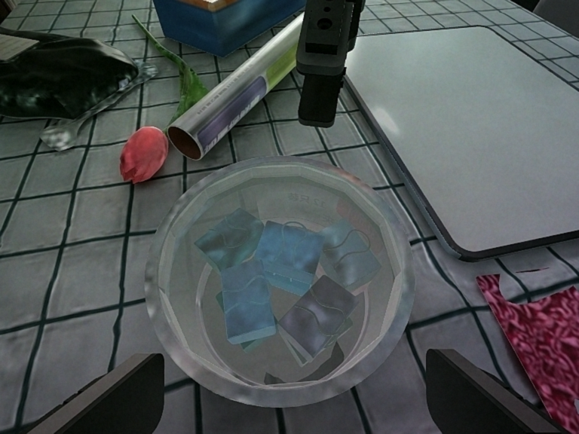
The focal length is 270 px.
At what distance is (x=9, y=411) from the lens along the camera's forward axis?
0.408 feet

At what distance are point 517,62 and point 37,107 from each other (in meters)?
0.480

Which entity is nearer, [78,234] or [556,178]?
[78,234]

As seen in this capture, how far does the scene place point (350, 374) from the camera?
8.2 cm

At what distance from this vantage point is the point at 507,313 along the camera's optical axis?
0.151 m

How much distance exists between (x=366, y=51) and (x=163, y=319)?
1.108 feet

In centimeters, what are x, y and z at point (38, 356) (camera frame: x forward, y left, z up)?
(13.6, 12.6, -7.0)

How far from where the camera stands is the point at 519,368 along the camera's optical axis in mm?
139

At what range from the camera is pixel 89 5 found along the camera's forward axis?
0.382 meters

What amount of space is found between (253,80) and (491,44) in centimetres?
30.1

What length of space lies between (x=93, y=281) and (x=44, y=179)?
10.4cm

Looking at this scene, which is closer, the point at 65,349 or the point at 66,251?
the point at 65,349

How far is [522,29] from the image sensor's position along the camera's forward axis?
1.196 feet

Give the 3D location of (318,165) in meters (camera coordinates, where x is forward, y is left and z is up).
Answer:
(0.130, -0.014, 0.025)

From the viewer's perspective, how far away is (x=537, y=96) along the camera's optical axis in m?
0.264

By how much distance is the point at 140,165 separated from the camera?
0.183m

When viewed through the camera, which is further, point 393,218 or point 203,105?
point 203,105
